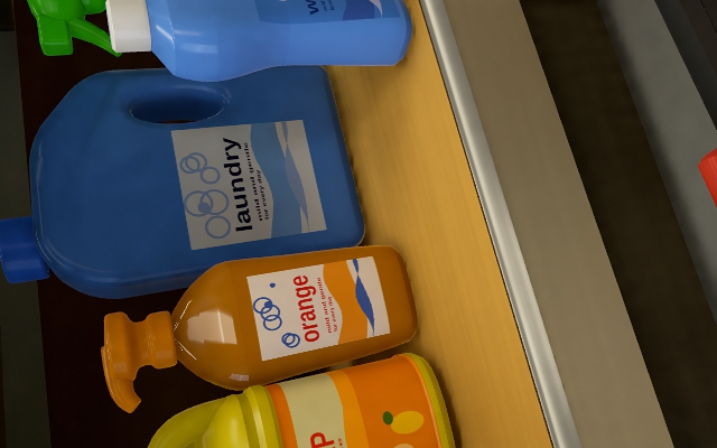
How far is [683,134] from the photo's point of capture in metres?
0.399

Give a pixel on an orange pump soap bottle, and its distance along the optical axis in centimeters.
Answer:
(229, 344), 38.9 centimeters

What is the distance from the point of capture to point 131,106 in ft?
1.566

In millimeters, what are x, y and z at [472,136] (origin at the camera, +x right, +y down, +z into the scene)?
(65, -51, 349)

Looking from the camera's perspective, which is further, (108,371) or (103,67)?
(103,67)

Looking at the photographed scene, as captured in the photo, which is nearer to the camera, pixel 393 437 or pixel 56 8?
pixel 393 437

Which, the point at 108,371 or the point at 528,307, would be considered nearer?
the point at 528,307

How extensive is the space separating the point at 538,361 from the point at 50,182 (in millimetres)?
350

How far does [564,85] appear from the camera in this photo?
1.374ft

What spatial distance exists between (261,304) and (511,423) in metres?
0.172

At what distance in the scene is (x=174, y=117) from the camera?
0.532 metres

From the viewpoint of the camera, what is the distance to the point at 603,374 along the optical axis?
0.306 meters

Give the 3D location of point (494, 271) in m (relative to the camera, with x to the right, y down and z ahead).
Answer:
(0.076, 0.027, 0.340)

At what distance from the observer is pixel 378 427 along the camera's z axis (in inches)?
15.16

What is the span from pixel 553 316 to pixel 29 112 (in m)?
0.721

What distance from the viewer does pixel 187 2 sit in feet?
1.116

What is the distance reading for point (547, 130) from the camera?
33.4 centimetres

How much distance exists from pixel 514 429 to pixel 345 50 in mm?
248
